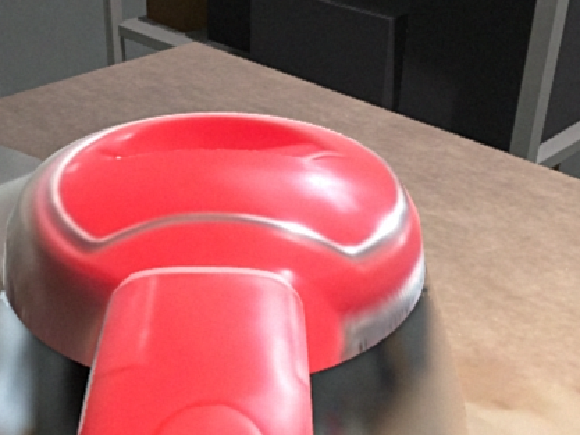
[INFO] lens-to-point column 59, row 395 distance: 16.3 centimetres
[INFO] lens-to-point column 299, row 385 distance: 13.0 centimetres
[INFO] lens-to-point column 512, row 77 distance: 127.8 centimetres
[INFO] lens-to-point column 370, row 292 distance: 16.5 centimetres
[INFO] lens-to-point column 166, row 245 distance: 16.0 centimetres
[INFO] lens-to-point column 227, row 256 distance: 15.9 centimetres
